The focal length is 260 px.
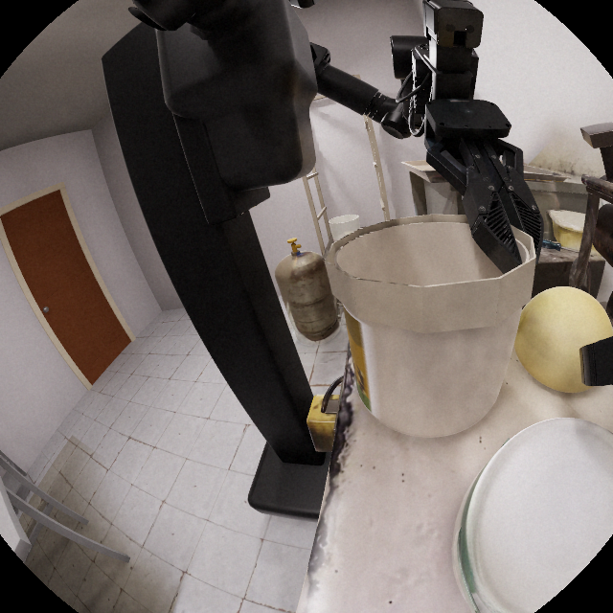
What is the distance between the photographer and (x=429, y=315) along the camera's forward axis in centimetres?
12.1

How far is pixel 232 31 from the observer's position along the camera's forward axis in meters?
0.198

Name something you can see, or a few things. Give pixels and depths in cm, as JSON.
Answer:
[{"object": "large white bucket", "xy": [453, 342], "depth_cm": 12.9}, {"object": "gas cylinder", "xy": [318, 299], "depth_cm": 173.6}]

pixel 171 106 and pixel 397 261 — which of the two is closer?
pixel 397 261

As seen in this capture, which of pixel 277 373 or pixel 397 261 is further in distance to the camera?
pixel 277 373

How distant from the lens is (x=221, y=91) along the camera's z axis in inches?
10.49

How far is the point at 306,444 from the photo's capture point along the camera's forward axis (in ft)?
2.616

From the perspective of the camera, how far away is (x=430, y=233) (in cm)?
23.4

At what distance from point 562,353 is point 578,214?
0.653 m

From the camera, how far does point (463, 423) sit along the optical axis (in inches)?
6.44

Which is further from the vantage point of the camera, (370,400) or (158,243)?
(158,243)

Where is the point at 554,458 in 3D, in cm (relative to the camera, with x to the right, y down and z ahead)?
(17.7, 10.8, 10.5)

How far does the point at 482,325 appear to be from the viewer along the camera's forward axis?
0.116 meters

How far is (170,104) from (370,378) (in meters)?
0.448

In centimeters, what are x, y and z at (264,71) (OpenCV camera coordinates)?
(-5.4, -30.3, 24.1)

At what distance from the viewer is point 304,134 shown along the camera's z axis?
0.365 meters

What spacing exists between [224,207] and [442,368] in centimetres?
38.2

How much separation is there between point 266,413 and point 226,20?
34.06 inches
